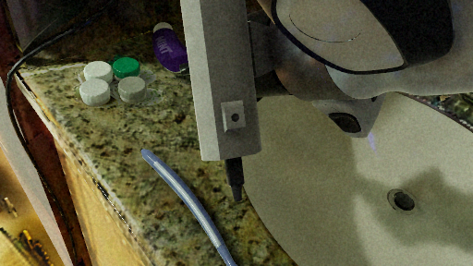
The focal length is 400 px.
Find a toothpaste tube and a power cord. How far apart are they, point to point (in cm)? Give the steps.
Toothpaste tube: at (176, 54), depth ≈ 47.9 cm
Power cord: at (12, 72), depth ≈ 45.8 cm
Offset across the image ≈ 18.9 cm
Depth offset = 47.9 - 45.8 = 2.1 cm
Straight-line distance = √(offset across the image² + depth offset²) = √(18.9² + 2.1²) = 19.0 cm
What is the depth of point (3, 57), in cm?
46.7
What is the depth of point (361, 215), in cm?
58.2
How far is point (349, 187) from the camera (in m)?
0.61
